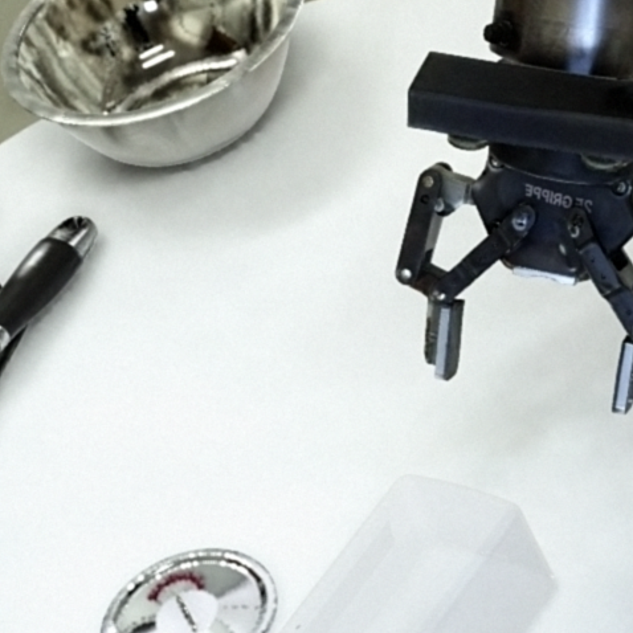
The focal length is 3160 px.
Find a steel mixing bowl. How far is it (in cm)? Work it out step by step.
Location: (194, 57)
Edges: (1, 61), (284, 61)
Apparent size = 284 - 1 = 283 px
Real size: about 18.2 cm
Distance = focal length * real size / apparent size = 3160 * 18.2 / 283 = 203.2 cm
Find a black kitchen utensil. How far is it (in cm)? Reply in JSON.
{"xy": [70, 241], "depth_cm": 194.3}
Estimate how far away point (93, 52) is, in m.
2.06
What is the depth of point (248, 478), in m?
1.77
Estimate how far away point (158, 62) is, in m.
2.07
